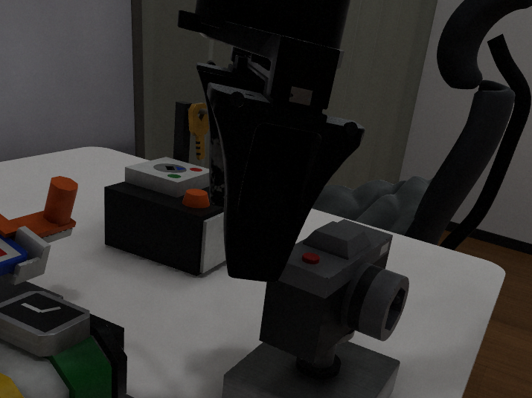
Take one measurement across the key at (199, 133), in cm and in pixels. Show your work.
Real size ≈ 5.4 cm
Edge pixels: (197, 103), (201, 159)
Apparent size = √((201 - 197)² + (159 - 103)²) = 56 px
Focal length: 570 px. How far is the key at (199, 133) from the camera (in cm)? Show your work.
Distance from the camera = focal length × real size / apparent size = 570 × 5.4 / 56 = 55.0 cm
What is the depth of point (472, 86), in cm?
112.3
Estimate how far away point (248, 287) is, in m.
0.495
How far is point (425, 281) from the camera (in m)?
0.571
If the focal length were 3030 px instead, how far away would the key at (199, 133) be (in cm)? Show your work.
Distance from the camera = focal length × real size / apparent size = 3030 × 5.4 / 56 = 292.2 cm
